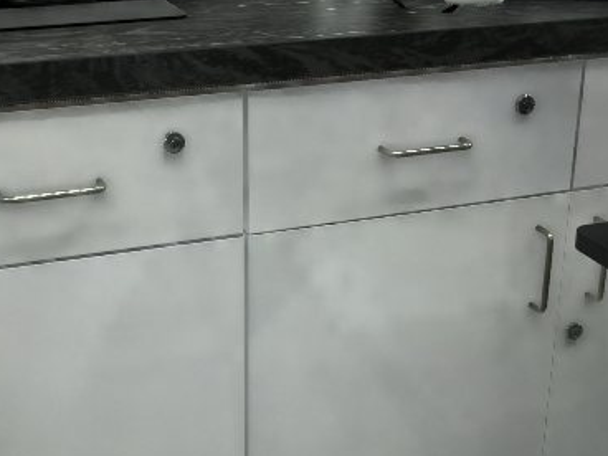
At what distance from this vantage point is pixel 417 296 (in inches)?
52.64

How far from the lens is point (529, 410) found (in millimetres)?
1469

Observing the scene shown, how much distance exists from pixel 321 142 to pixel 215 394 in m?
0.306

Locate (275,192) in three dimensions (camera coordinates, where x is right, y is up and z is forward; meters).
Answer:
(-0.031, 0.038, 1.215)

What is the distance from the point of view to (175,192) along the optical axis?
3.837 feet

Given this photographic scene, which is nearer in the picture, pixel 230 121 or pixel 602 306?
pixel 230 121

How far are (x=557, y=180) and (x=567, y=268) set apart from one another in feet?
0.397

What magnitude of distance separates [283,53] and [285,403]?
0.412 meters

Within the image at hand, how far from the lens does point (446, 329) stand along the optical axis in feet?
4.499

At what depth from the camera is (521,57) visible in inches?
50.11

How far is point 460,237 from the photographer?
52.48 inches

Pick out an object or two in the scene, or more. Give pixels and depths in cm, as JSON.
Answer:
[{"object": "black mat", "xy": [60, 19], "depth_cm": 123.6}, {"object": "white drawer", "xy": [473, 142], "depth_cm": 129.5}, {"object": "cabinet door", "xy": [418, 415], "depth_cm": 139.9}]

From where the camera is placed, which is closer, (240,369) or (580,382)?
(240,369)

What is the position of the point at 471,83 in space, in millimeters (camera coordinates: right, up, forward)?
(185, 160, 1268)

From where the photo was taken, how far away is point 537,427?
1.484 m

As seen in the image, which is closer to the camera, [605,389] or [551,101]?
[551,101]

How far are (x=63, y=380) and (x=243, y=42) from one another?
40.2 cm

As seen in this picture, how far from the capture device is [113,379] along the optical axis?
1213 mm
